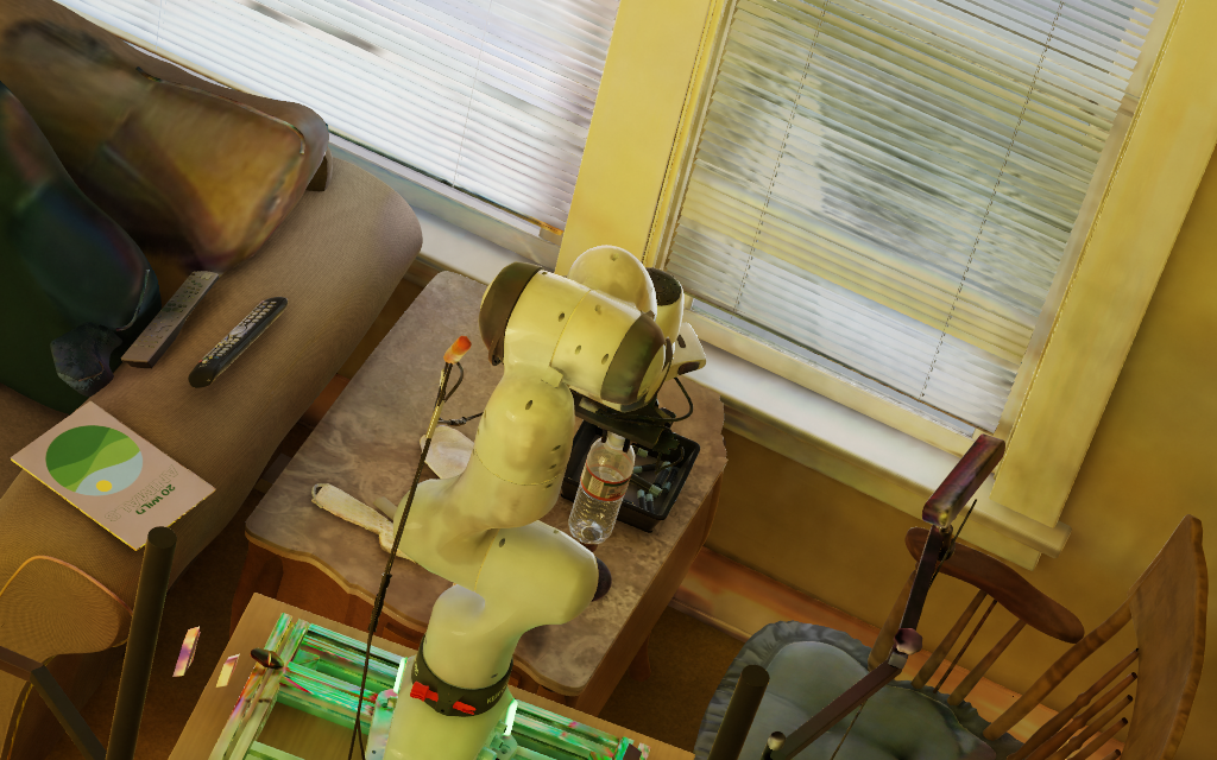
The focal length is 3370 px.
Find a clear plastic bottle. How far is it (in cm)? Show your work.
Position in the image: (600, 483)
Edge pixels: (578, 484), (622, 498)
Size in the image = sqrt((622 - 578)^2 + (498 - 484)^2) = 46 px
Physical size: about 6.2 cm
Depth = focal length * physical size / size in the image = 3370 * 6.2 / 46 = 454.2 cm
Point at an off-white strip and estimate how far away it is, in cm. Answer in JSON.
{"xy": [366, 518], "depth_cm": 471.2}
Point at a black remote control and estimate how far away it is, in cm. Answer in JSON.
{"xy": [277, 306], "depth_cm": 471.3}
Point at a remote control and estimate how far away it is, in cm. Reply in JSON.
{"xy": [150, 352], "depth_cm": 466.6}
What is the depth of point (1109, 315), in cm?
474.2
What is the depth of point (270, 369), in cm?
469.1
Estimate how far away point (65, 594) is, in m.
4.431
